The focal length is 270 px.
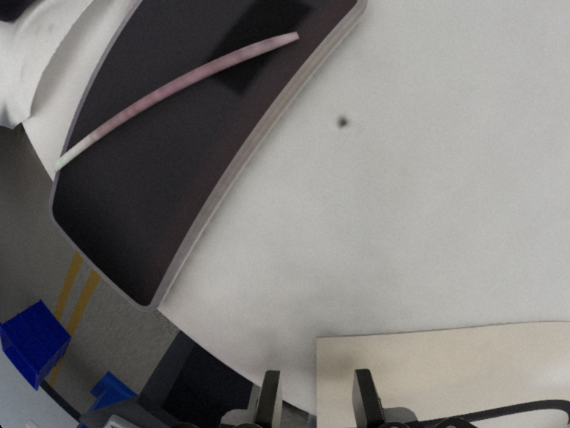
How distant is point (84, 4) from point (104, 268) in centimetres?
12.3

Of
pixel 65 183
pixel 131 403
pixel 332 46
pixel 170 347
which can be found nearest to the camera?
pixel 332 46

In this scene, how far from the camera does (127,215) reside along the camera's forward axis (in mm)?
97

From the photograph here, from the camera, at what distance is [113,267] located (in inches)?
4.15

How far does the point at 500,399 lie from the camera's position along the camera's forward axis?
0.399 feet

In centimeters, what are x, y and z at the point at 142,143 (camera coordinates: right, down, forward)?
(-5.4, -2.5, 8.8)

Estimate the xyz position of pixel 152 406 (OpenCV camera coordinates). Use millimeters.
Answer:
(-118, 164, 168)

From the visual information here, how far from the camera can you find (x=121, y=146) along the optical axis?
8.9cm

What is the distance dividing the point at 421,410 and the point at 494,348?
63 millimetres

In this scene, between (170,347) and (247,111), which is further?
(170,347)

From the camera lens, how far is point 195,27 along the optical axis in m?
0.074

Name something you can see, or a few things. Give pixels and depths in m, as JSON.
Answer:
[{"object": "thin pink stick", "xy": [149, 99], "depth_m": 0.078}]

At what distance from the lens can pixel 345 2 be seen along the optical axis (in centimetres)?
6.6

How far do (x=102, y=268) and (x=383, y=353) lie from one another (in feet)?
0.463

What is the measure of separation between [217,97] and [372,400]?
0.122m

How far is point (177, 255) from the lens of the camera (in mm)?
98

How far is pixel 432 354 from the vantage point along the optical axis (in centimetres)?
11.0

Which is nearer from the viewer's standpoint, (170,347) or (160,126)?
(160,126)
